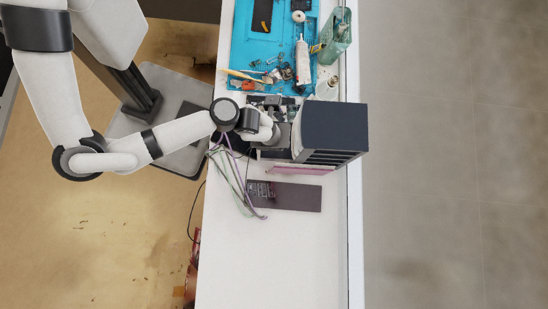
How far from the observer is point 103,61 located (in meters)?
0.877

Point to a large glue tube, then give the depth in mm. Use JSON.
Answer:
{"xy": [301, 50], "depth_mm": 1081}

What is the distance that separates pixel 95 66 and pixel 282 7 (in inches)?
26.67

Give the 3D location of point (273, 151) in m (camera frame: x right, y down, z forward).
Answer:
(-0.001, -0.011, 0.975)

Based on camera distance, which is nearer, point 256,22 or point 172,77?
point 256,22

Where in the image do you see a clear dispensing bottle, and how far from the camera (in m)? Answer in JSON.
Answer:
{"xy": [329, 94], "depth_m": 1.058}

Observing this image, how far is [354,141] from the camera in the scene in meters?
0.794

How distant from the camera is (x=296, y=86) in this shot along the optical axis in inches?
42.66

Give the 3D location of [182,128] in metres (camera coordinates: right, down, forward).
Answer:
(-0.186, -0.053, 0.642)

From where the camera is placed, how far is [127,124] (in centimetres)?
150.8

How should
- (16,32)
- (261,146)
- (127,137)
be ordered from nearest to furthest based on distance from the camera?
(16,32)
(127,137)
(261,146)

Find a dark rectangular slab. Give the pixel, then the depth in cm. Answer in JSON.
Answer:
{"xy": [307, 201], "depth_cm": 98.9}

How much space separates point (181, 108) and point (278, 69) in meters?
0.649

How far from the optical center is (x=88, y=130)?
0.576 meters

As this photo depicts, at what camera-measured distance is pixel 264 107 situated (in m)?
0.823

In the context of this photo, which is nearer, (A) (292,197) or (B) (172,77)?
(A) (292,197)

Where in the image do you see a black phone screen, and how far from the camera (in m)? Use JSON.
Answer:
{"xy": [260, 13], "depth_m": 1.139}

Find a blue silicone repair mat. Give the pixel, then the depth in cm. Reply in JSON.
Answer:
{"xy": [289, 34], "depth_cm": 113.4}

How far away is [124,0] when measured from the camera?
776mm

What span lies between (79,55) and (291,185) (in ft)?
2.577

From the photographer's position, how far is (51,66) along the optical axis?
49.3 cm

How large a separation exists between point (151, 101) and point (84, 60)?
437 millimetres
